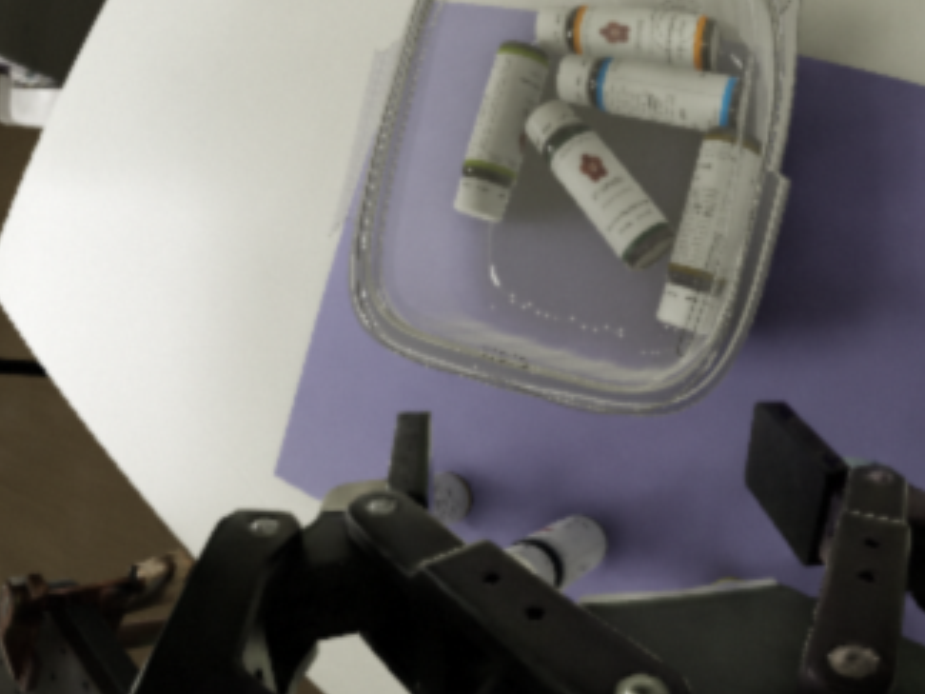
The lateral and vertical move bringing the gripper in line with the clear plastic container at column 660, row 49 is 0.039 meters to the right and 0.094 meters up.
Right now, the bottle at column 569, row 538 is 0.104 meters from the gripper tips.
Right now, the spot at pixel column 272, row 398 is 0.249 meters from the gripper tips.
